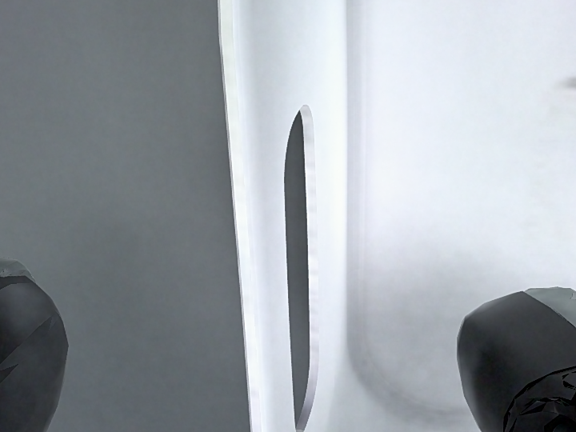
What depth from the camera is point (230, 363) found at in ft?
0.883

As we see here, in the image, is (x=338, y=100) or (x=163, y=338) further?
(x=163, y=338)

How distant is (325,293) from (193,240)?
0.206 ft

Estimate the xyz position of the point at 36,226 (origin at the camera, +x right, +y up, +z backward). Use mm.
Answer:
(-71, -3, -252)

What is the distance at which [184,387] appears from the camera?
0.276 metres

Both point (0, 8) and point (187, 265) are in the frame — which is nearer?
point (0, 8)

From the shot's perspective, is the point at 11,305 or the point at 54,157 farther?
the point at 54,157

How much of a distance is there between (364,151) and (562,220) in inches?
2.13

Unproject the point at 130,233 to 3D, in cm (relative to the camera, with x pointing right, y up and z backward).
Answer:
(-4.4, -0.5, -25.0)

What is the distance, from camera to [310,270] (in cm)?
18.6

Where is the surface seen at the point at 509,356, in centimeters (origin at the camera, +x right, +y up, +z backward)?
(2.5, -1.6, -10.3)

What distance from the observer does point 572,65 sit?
209 mm

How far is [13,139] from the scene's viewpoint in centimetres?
23.9

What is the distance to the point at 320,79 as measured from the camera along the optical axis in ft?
0.564

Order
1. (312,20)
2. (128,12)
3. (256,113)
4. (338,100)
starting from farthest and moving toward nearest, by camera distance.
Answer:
(128,12) > (338,100) > (312,20) > (256,113)

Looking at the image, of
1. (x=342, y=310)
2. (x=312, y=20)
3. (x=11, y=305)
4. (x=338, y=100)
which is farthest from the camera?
(x=342, y=310)

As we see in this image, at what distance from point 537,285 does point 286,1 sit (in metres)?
0.130

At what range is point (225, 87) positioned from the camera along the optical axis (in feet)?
0.399

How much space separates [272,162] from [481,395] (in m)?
0.054

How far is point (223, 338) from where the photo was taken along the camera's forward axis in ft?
0.868

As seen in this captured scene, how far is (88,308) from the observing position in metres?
0.265

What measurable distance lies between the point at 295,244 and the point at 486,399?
0.145 m

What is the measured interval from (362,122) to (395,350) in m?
0.072
